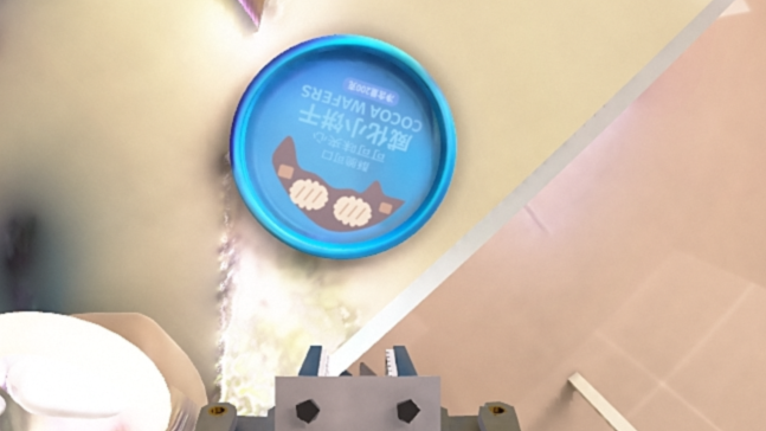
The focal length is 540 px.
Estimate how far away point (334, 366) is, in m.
0.31
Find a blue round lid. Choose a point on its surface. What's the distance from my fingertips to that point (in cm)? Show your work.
Where the fingertips would meet: at (357, 375), depth ≈ 21.3 cm
Blue round lid: at (349, 115), depth ≈ 26.6 cm
Ahead = object depth - fingertip depth = 26.6 - 21.3 = 5.3 cm
Right of the fingertips ≈ -0.4 cm
Down from the fingertips ≈ -12.2 cm
Straight-line distance = √(ahead² + right² + down²) = √(5.3² + (-0.4)² + (-12.2)²) = 13.3 cm
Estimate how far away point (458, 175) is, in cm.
28.6
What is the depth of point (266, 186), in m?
0.27
